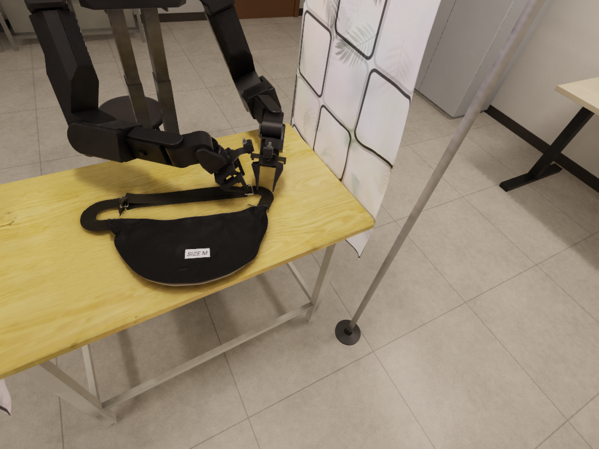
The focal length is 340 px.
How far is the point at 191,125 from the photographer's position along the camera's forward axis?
2.442 meters

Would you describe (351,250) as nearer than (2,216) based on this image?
No

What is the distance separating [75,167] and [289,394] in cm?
179.1

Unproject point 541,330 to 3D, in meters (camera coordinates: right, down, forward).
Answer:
(1.219, 0.534, 1.702)

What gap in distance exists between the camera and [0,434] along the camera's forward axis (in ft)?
3.831

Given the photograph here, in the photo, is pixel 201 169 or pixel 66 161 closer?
pixel 201 169

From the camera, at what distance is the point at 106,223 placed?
0.876 m

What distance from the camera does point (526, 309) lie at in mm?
1773

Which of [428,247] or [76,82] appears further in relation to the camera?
[428,247]

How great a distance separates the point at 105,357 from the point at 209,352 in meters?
0.467

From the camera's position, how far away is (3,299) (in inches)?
28.79

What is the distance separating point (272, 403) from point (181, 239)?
2.749 feet

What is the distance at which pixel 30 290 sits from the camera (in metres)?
0.751

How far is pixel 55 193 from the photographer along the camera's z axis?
3.077 ft

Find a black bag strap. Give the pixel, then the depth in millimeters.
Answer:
(128,198), 936 millimeters

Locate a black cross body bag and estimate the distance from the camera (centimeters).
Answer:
[165,259], 82.2 centimeters

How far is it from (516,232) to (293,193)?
5.810ft

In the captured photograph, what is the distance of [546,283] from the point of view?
1.904 m

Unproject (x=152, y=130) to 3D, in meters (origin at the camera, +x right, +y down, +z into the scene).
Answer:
(-0.373, -0.240, 0.861)
